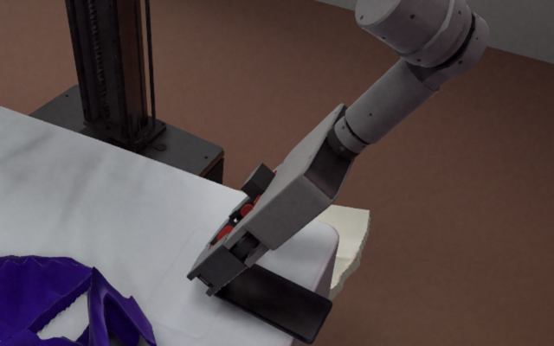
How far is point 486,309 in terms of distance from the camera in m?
1.71

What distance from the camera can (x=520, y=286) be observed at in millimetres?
1788

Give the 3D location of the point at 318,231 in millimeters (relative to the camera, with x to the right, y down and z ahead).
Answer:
(64, 90, 855)

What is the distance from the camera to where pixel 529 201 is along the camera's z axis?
2094mm

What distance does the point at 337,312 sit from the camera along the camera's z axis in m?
1.64

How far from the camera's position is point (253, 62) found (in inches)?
102.47

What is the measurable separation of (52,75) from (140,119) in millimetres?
1106

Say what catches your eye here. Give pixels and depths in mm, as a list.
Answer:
- black phone [288, 315]: 729 mm

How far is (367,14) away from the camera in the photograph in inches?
18.66

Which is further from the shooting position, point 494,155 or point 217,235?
point 494,155

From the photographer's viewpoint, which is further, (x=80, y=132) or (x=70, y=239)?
(x=80, y=132)

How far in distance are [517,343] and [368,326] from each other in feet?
1.46

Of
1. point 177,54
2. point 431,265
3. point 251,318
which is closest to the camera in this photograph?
point 251,318

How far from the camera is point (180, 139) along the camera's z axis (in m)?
1.50

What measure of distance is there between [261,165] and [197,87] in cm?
179.6

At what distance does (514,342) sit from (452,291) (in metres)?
0.23

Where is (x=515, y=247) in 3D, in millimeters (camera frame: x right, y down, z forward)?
(823, 259, 1911)

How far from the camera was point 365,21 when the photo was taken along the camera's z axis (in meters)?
0.47
